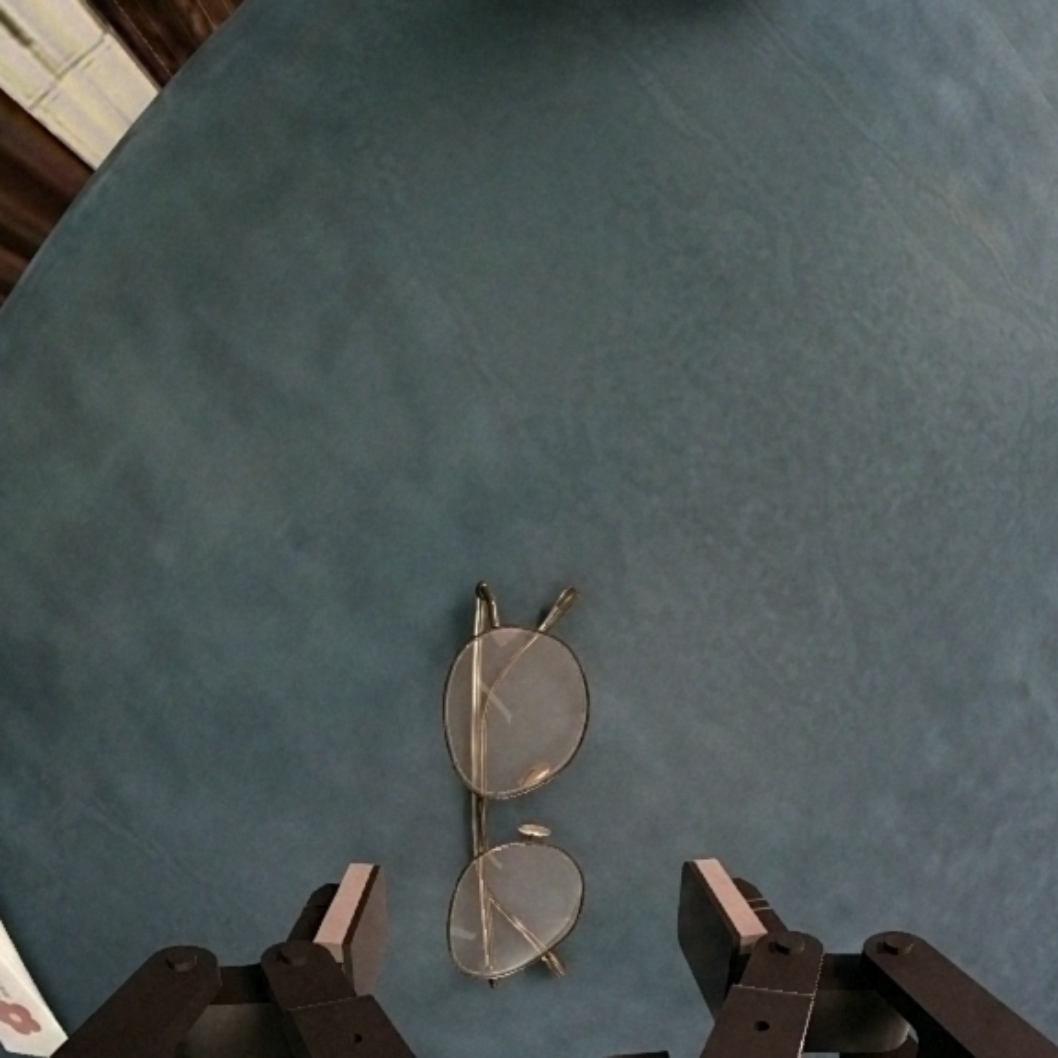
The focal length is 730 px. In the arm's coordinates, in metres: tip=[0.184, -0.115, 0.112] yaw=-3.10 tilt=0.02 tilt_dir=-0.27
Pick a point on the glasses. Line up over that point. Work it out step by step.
Glasses: pixel (520, 671)
Going straight down, the gripper lands at: (528, 782)
Gap right in the image ≈ -0.003 m
Gap up in the image ≈ 0.041 m
Image right, in the arm's axes = (cos(yaw), sin(yaw)) = (cos(-3.10), sin(-3.10)) = (-0.999, -0.042)
Image up, in the arm's axes = (-sin(yaw), cos(yaw)) = (0.042, -0.999)
Move = gap right × image right + gap up × image up = -0.003 × (-0.999, -0.042) + 0.041 × (0.042, -0.999) = (0.005, -0.041) m
Target = tip + move = (0.184, -0.115) + (0.005, -0.041) = (0.189, -0.156) m
Length of the move = √(0.005² + (-0.041)²) = 0.041 m
Lined up to begin with (within 0.02 m)? 0.041 ≥ 0.02, so no
